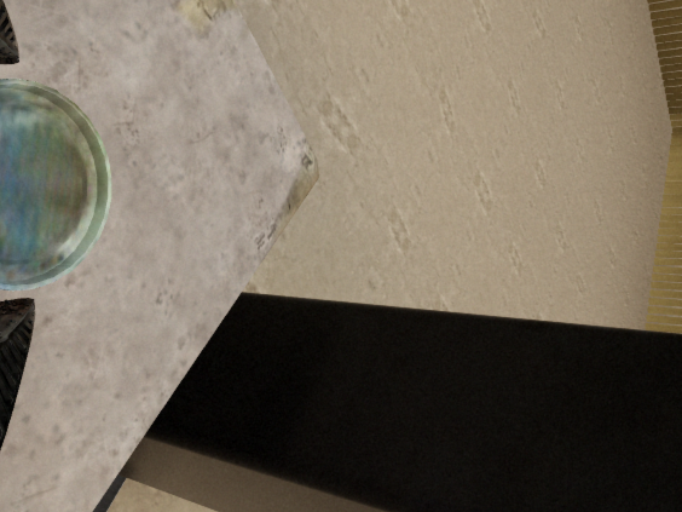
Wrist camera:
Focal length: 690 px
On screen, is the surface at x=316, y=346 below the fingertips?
yes
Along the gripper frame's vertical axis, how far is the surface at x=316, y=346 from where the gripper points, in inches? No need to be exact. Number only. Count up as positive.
-5
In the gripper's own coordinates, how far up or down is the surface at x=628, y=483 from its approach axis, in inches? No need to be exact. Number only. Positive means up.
-6
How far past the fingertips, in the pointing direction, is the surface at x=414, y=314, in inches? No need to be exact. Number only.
13
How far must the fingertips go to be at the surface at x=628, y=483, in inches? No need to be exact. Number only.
13
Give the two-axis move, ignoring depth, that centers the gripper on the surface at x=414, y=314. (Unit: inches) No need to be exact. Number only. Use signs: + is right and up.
6, -4
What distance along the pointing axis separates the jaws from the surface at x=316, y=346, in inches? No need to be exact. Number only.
13
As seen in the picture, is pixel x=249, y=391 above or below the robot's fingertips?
below
